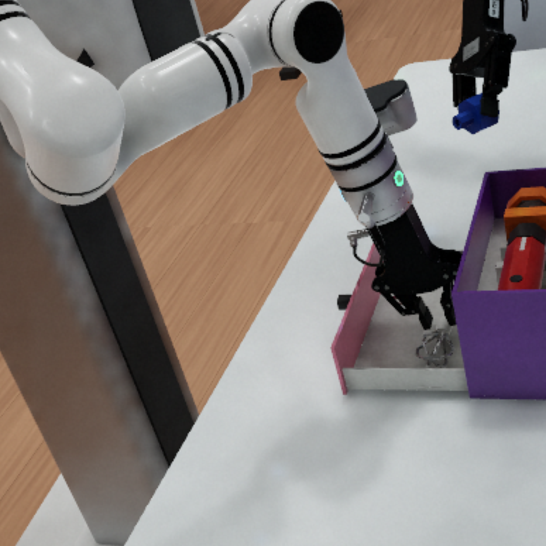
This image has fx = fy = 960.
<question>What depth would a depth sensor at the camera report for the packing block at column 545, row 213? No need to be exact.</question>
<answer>Somewhere near 36 inches.</answer>
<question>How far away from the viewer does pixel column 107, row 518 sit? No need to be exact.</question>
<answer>54 inches.</answer>
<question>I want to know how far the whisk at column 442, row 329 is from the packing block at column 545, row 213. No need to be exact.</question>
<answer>~6 inches</answer>
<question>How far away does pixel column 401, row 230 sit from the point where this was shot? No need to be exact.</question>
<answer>It's roughly 35 inches from the lens.</answer>
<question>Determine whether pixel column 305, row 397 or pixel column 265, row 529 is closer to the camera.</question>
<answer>I'd say pixel column 265, row 529.</answer>
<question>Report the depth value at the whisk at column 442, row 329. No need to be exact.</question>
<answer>Its depth is about 37 inches.</answer>
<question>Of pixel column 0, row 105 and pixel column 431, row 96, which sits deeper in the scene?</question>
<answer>Pixel column 431, row 96 lies farther out.</answer>
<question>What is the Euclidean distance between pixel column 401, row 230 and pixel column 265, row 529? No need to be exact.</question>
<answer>Roughly 12 inches.</answer>
